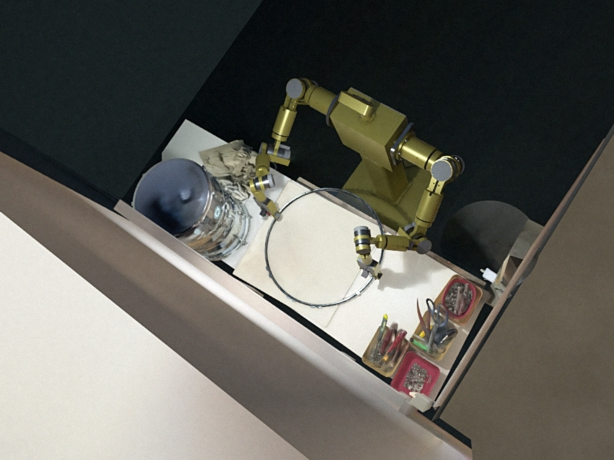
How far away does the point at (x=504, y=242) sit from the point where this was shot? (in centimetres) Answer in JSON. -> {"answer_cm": 272}
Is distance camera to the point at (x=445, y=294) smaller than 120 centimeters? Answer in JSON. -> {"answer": false}
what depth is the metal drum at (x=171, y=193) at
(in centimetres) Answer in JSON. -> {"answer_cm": 252}
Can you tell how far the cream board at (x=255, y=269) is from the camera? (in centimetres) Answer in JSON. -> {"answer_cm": 281}
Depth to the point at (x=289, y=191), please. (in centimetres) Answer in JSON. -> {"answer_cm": 288}
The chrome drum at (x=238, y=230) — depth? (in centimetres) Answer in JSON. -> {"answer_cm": 279}
